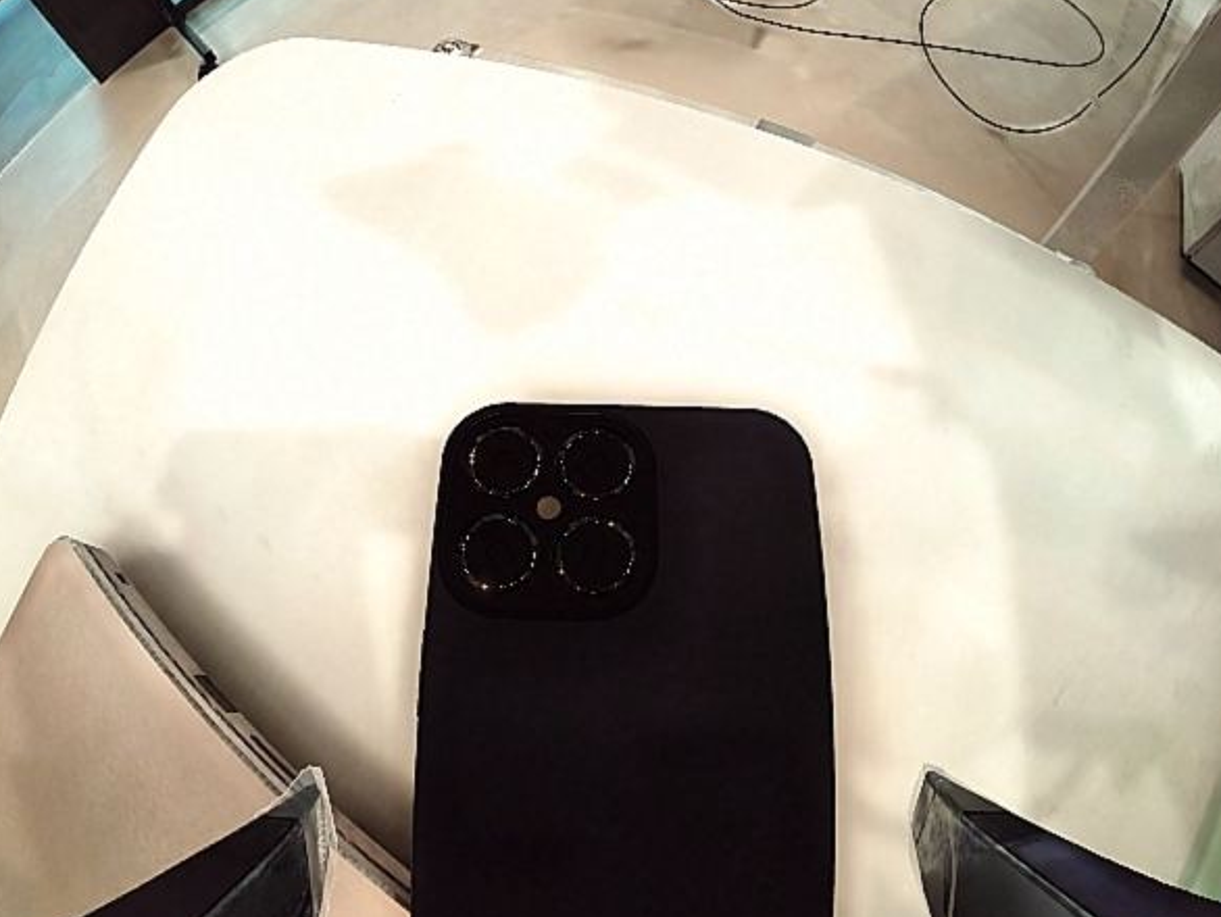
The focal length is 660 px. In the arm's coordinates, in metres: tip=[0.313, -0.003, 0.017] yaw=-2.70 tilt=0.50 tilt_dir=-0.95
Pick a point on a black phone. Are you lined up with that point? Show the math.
Black phone: pixel (580, 742)
Going straight down, the gripper lands at: (630, 792)
Gap right in the picture ≈ -0.009 m
Gap up in the picture ≈ 0.010 m
Picture right, in the arm's axes = (cos(yaw), sin(yaw)) = (cos(-2.70), sin(-2.70)) = (-0.904, -0.427)
Picture up, in the arm's axes = (-sin(yaw), cos(yaw)) = (0.427, -0.904)
Move = gap right × picture right + gap up × picture up = -0.009 × (-0.904, -0.427) + 0.010 × (0.427, -0.904) = (0.012, -0.005) m
New position = tip + move = (0.313, -0.003) + (0.012, -0.005) = (0.325, -0.008) m
Length of the move = √(0.012² + (-0.005)²) = 0.013 m
Lined up (within 0.02 m)? 0.013 < 0.02, so yes
